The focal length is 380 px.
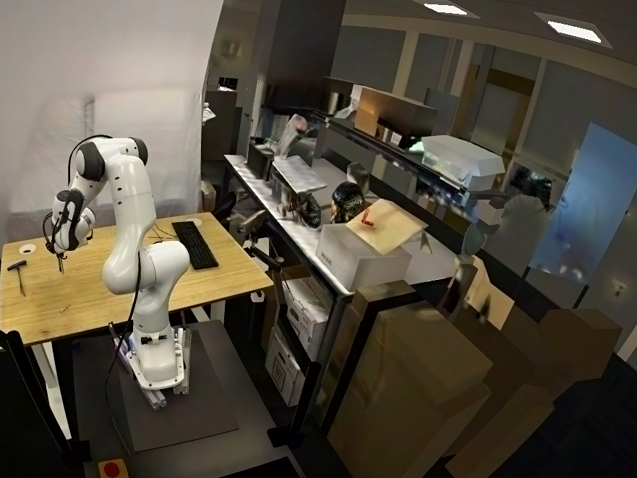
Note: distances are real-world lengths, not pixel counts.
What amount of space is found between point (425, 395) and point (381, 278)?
0.550 meters

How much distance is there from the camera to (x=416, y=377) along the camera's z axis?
1217 mm

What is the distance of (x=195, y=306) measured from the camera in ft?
4.826

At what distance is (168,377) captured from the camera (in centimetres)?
99.6

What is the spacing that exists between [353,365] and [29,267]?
1544 mm

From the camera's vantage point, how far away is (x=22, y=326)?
1.084 meters

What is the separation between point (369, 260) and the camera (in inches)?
58.11

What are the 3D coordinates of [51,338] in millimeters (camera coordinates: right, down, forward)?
(-973, 360, 1096)

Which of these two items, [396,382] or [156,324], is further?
[396,382]

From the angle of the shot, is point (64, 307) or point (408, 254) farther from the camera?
point (408, 254)

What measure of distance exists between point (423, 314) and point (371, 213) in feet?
1.692

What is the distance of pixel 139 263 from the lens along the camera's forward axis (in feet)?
2.834

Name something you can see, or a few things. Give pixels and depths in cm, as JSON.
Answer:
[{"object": "emergency stop box", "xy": [118, 475], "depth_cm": 71.2}, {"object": "black keyboard", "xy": [195, 241], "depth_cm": 183.4}, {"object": "white carton", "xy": [360, 262], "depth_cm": 145.6}, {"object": "large carton", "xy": [369, 387], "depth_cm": 144.8}]

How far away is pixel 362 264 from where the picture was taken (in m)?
1.469

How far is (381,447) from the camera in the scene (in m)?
1.394

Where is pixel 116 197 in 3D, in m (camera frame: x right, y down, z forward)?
(-0.510, -0.108, 0.852)

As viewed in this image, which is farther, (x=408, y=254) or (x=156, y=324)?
(x=408, y=254)

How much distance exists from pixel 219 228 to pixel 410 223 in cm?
105.9
